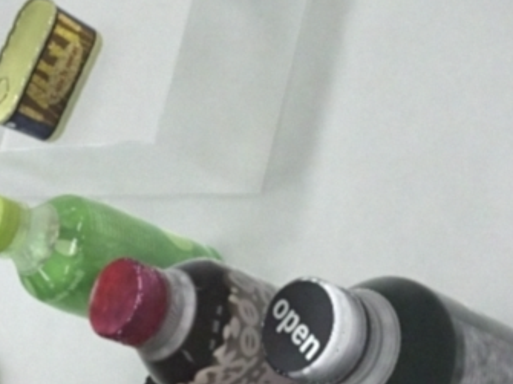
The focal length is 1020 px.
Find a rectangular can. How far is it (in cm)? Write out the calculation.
Position in the image: (42, 34)
Edges: (13, 131), (67, 12)
Apparent span = √((67 - 13)² + (131 - 12)²) = 131 px
True span ≈ 9.7 cm
Depth = focal length · true span / apparent span = 1020 · 9.7 / 131 = 75.5 cm
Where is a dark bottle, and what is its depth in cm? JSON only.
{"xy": [473, 378], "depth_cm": 37.7}
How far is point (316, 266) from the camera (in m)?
0.55
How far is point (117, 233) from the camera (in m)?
0.54
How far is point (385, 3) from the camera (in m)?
0.58
